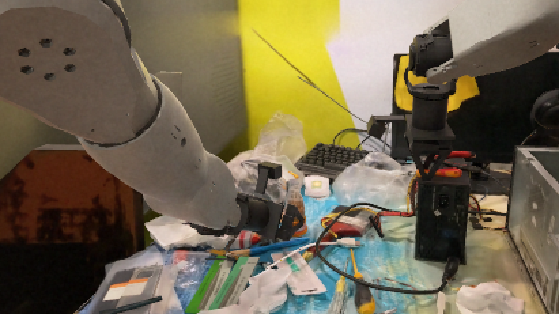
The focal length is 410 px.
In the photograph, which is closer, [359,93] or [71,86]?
[71,86]

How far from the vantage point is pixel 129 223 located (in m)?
0.861

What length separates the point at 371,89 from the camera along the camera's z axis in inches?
50.62

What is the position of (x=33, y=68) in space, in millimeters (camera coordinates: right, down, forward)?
(-170, -61, 289)

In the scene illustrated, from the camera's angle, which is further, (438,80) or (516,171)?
(516,171)

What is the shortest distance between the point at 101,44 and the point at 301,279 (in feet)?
1.724

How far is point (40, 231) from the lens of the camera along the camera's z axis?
938mm

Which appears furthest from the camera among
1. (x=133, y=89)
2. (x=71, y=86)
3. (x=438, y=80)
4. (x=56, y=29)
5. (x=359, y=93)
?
(x=359, y=93)

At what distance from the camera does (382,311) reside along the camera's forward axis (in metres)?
0.634

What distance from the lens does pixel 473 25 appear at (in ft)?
1.804

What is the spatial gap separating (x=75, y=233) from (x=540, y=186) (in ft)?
2.987

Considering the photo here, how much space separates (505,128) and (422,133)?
45.5 centimetres

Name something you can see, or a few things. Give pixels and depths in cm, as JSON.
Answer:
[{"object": "clear bag", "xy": [117, 284], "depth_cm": 73.4}]

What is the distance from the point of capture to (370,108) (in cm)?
130.7

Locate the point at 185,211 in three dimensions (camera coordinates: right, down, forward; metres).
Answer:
(-0.121, 0.070, 0.540)

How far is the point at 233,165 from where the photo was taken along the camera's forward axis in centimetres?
105.6

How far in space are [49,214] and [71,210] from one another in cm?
6.0

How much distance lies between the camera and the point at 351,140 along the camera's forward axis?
1.361 metres
